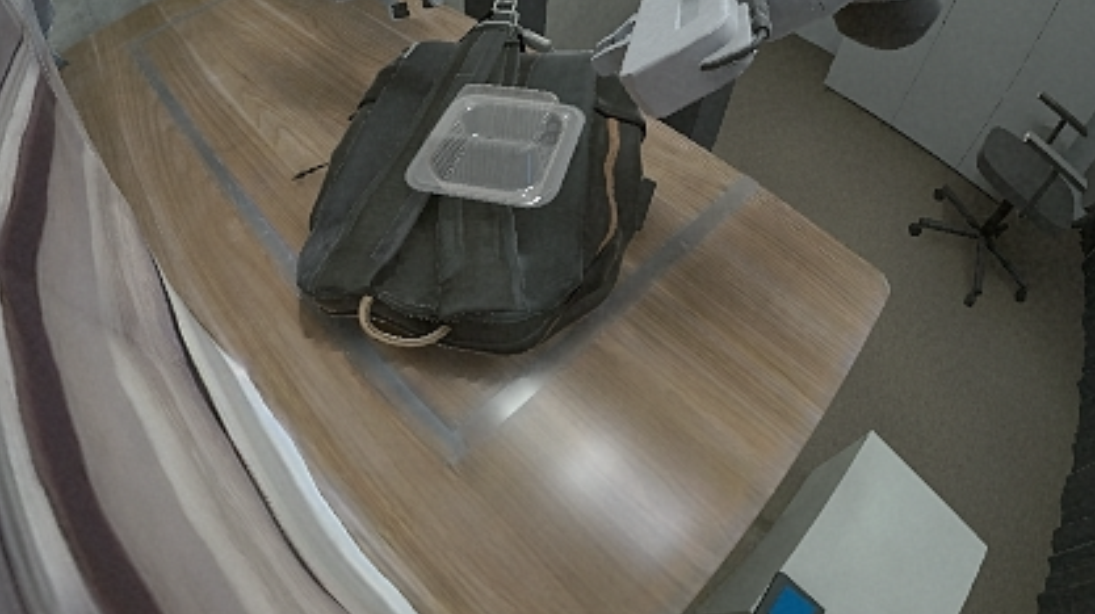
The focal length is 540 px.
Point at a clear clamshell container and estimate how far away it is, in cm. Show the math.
Position in the image: (492, 148)
Opposite edges: (430, 132), (572, 155)
Size in the image = √((572 - 430)² + (155 - 132)²) = 144 px
Physical size ≈ 12.5 cm
Distance = focal length · physical size / size in the image = 540 · 12.5 / 144 = 46.9 cm
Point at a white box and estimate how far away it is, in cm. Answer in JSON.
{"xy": [823, 583], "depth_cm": 85.1}
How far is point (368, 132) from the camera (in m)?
0.541
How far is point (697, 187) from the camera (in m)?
0.614
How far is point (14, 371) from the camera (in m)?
0.151
